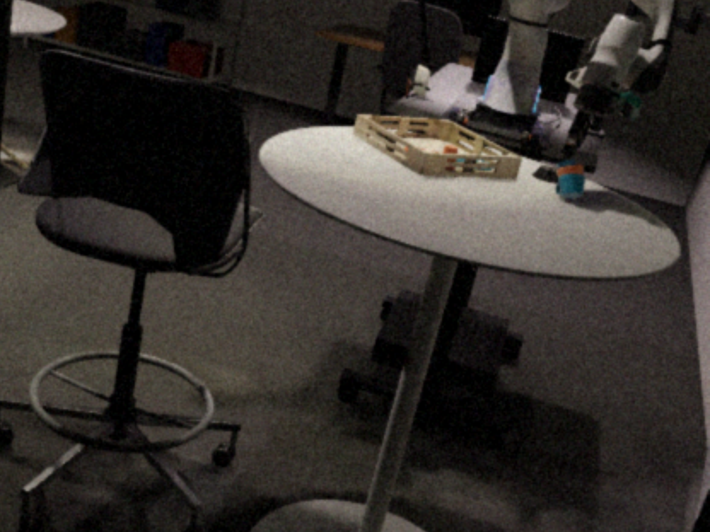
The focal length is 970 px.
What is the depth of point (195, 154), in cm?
217.7
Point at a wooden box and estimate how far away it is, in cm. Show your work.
Location: (413, 162)
Opposite edges: (365, 143), (511, 152)
Size in the image = √((511 − 365)² + (152 − 143)²) = 146 px
True size ≈ 34.7 cm
Distance = focal length × true size / size in the image = 970 × 34.7 / 146 = 230.5 cm
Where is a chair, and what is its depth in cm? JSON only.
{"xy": [108, 133], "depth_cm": 221.5}
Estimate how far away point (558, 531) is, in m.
2.85
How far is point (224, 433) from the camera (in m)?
3.01
